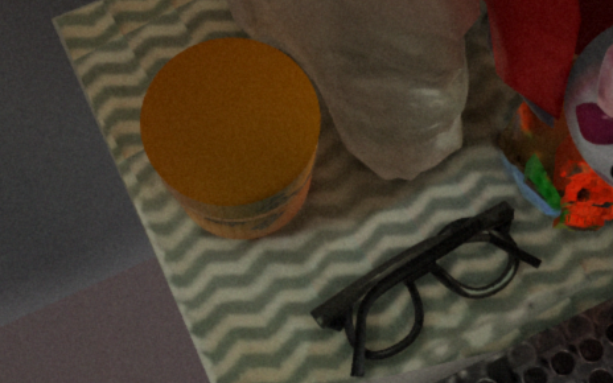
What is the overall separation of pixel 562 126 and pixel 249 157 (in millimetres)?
229

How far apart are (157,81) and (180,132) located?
3.3 cm

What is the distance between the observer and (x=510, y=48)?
449 mm

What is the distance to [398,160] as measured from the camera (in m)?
0.548

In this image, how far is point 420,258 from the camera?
0.531m

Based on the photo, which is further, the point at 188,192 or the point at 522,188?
the point at 522,188

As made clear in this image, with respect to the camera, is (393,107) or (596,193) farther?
(393,107)

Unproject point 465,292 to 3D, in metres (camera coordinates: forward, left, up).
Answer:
(0.544, -0.102, -0.065)

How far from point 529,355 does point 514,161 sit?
0.129 metres

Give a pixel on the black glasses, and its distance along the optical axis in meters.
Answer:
(490, 222), 0.542 meters

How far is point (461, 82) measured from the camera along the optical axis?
53.6 centimetres

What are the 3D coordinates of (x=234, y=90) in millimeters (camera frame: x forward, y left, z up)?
(477, 40, 56)

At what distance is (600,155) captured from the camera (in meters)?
0.421

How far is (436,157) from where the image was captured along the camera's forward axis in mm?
554

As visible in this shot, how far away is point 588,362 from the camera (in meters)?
0.506

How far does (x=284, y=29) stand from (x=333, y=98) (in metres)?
0.055

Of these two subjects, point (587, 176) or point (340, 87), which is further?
point (340, 87)

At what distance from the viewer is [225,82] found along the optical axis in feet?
1.568
